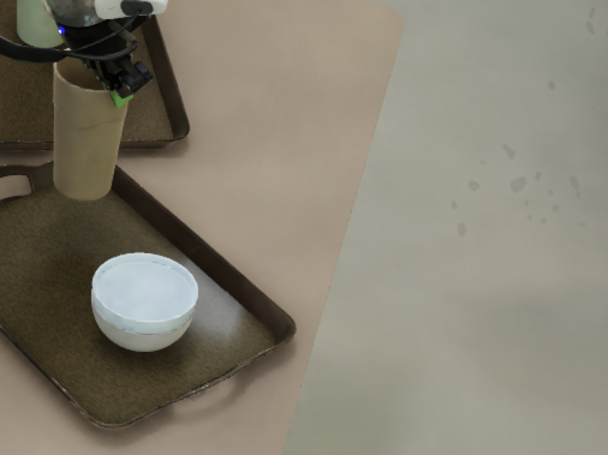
Tell me the width of the bowl @ (143,285) in the real world. Answer in a sentence.
Answer:
Width-wise, the bowl @ (143,285) comes in at 0.11 metres.
